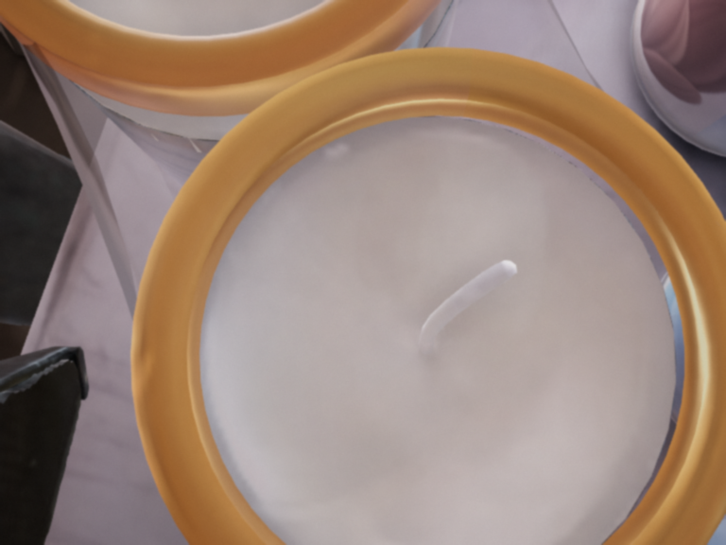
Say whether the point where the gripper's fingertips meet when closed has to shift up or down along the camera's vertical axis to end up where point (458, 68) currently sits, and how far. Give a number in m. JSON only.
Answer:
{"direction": "up", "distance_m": 0.033}

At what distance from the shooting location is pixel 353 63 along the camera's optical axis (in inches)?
3.88

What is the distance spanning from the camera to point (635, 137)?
0.10m

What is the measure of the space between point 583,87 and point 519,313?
0.117 feet

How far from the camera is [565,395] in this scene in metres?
0.12

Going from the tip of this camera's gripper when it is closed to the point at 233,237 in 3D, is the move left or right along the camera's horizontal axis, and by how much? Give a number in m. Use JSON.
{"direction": "left", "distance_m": 0.026}

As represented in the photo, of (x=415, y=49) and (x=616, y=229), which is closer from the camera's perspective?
(x=415, y=49)

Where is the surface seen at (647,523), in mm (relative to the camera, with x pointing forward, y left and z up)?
(93, -30, -27)

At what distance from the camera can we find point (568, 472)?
11.9 cm

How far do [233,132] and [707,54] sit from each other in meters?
0.14

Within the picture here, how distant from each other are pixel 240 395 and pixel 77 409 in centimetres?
2.3

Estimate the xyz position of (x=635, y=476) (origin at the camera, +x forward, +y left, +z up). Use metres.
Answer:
(0.117, -0.037, -0.027)

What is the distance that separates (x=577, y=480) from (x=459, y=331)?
25 mm

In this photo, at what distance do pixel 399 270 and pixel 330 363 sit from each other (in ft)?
0.05

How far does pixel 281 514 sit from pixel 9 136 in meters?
0.31

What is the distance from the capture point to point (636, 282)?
121 mm

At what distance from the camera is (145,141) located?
137 millimetres

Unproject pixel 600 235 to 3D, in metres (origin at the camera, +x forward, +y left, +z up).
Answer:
(0.122, -0.033, 0.005)

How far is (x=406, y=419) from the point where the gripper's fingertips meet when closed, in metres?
0.02

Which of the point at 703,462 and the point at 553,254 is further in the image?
the point at 553,254

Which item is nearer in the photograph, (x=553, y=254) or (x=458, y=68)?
(x=458, y=68)

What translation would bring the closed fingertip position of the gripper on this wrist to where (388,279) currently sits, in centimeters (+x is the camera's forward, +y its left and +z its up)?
(1.4, 0.4, 1.0)

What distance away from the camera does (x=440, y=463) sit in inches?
4.70

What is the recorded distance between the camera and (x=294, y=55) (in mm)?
98

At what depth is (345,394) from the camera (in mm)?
121
